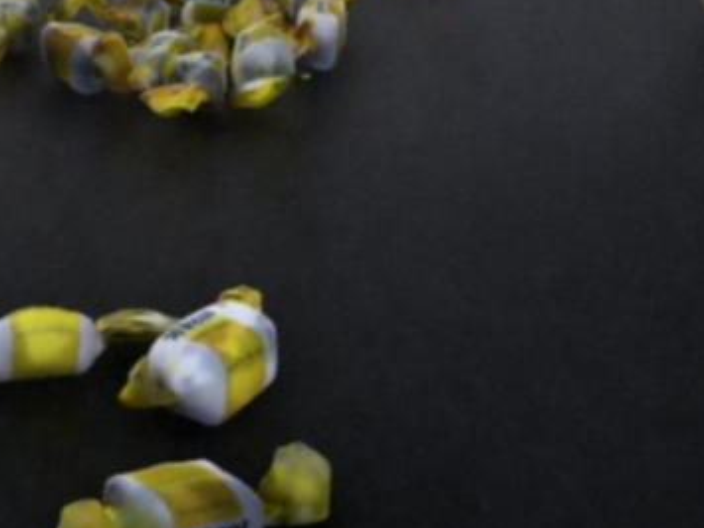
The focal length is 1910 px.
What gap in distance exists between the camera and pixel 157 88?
462 millimetres

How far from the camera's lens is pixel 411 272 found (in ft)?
1.303

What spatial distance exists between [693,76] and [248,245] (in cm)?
16.1

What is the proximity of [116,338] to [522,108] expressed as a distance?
0.165 meters

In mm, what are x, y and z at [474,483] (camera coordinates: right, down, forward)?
(21, 37, 324)

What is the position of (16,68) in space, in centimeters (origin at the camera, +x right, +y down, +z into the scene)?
(-8.9, -5.2, 50.3)

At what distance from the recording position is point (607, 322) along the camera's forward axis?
379 mm

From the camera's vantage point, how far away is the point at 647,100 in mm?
494

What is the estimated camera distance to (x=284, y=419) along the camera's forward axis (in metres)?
0.341

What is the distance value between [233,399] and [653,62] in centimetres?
22.6

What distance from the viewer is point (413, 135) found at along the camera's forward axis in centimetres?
46.7

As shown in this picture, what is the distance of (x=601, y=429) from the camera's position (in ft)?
1.119

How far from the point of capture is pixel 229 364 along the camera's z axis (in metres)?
0.335

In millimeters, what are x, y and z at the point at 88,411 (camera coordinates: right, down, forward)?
(-47, 26, 342)

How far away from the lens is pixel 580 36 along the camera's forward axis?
0.539 meters

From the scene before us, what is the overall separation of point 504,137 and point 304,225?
2.86 inches

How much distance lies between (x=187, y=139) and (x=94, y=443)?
14.2 centimetres

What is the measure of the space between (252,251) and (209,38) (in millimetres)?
114
